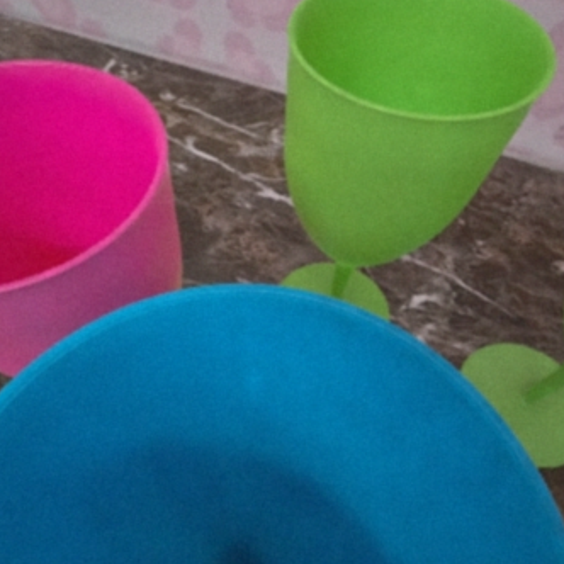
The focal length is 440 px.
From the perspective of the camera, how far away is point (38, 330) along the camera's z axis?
0.100 meters

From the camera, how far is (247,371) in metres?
0.093

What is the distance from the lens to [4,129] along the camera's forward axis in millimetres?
140

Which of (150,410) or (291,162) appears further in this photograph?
(291,162)

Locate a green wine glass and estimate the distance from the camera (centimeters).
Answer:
(401, 167), 14.0 centimeters

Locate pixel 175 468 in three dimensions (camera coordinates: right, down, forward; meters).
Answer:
(-0.030, 0.053, 0.116)

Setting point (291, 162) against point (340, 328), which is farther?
point (291, 162)

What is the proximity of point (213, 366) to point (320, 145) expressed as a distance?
8.9 centimetres

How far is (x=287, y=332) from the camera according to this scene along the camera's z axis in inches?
3.14

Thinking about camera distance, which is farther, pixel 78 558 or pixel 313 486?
pixel 313 486

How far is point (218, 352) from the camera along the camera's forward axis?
0.086m

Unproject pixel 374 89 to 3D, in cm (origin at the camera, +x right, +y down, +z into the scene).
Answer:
(4.0, -8.3, 20.4)

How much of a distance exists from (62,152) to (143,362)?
0.107m

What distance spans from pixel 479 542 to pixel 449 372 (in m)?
0.029

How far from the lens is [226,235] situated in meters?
0.314

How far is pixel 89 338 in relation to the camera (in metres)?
0.065

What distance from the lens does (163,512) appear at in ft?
0.383

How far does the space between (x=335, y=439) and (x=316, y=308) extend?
0.161 ft
